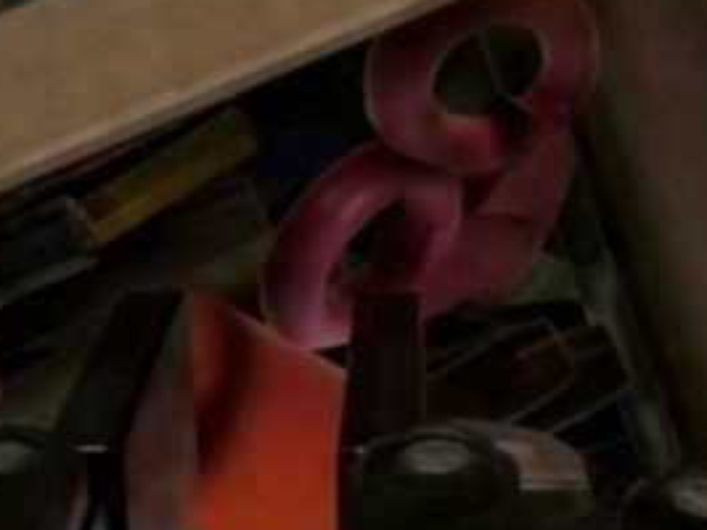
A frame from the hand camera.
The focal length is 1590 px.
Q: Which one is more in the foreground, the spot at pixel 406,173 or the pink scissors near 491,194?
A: spot at pixel 406,173
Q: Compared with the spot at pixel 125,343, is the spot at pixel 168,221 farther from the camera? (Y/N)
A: Y
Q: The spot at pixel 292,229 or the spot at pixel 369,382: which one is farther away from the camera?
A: spot at pixel 292,229
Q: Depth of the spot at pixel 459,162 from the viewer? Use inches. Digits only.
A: 6.7
